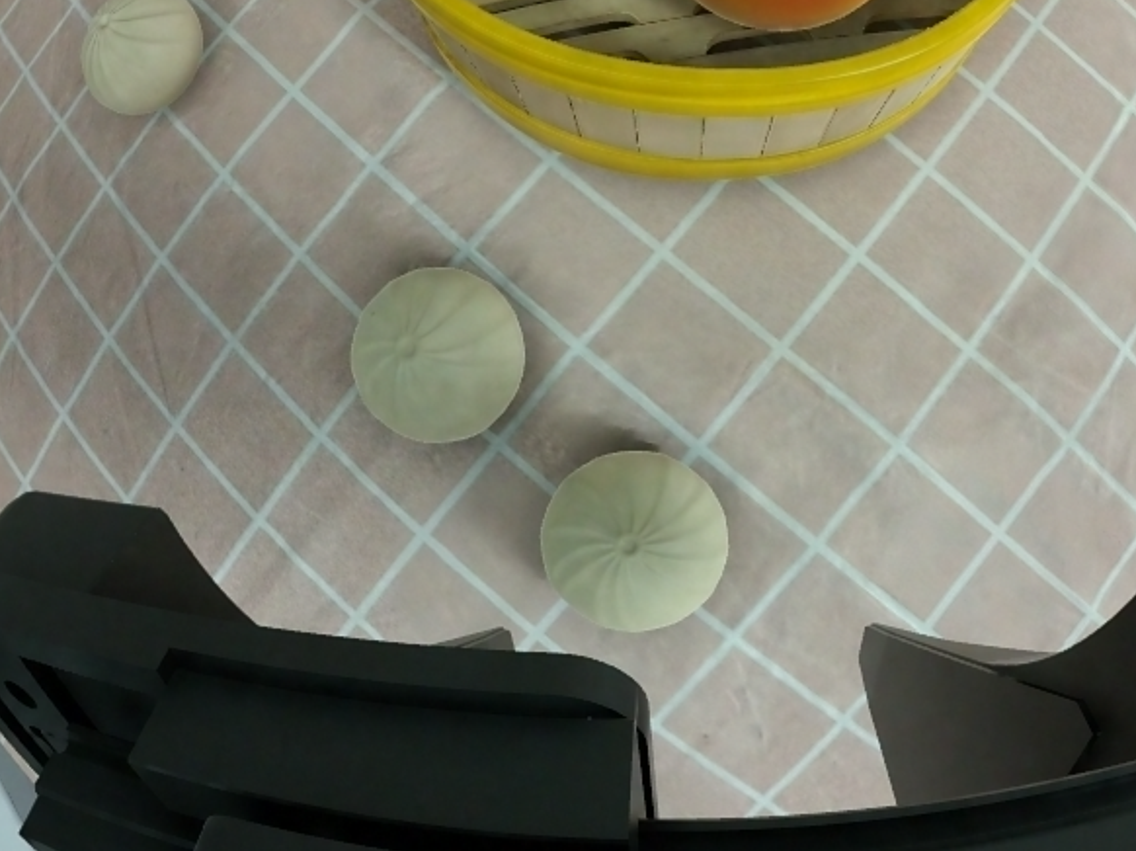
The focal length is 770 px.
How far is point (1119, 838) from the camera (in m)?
0.03
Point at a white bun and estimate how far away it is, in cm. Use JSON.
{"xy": [658, 537], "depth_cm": 19.2}
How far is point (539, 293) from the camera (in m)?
0.23
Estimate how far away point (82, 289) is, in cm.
23.5
